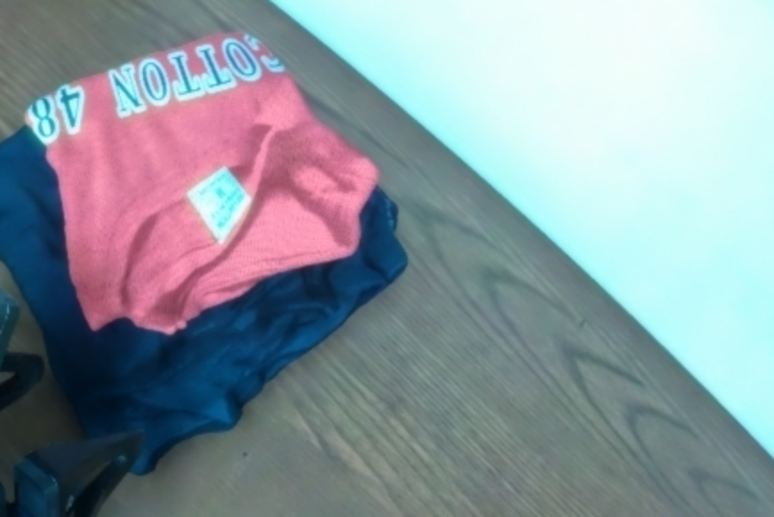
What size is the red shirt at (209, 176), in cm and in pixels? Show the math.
Real size ≈ 18.8 cm
Edges: (64, 228), (335, 132)
Size in pixels = √((335 − 64)² + (228 − 132)²) = 288 px
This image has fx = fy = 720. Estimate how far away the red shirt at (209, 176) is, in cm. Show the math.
Depth = focal length × real size ÷ size in pixels = 720 × 18.8 ÷ 288 = 47.0 cm
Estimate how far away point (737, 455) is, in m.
0.674
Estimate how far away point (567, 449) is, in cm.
61.1
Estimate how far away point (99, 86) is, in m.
0.504
